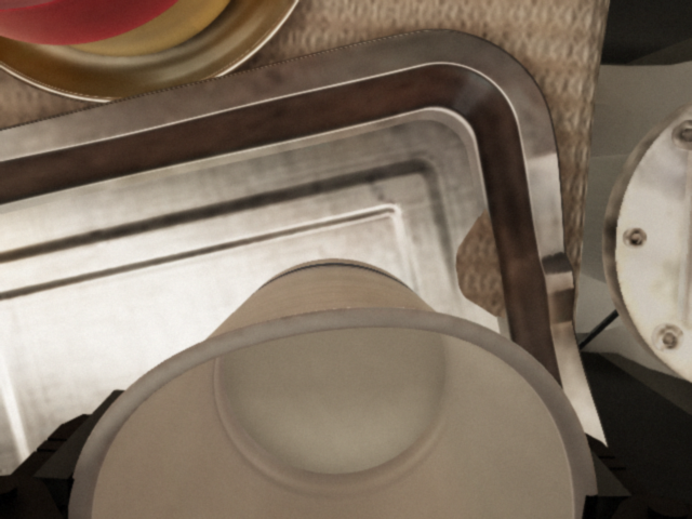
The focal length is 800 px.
The depth of pixel [23, 306] is 28.0 centimeters.
In this image, the depth of pixel [132, 218] is roughly 27.7 centimeters.
Pixel [568, 426] is at a depth of 11.0 centimeters.
Pixel [346, 350] appears at a camera distance of 19.0 centimeters.
The z-distance from the camera to pixel [75, 230] is 27.7 centimeters.
Pixel [298, 421] and pixel [568, 426] sit about 9.5 centimeters from each other.
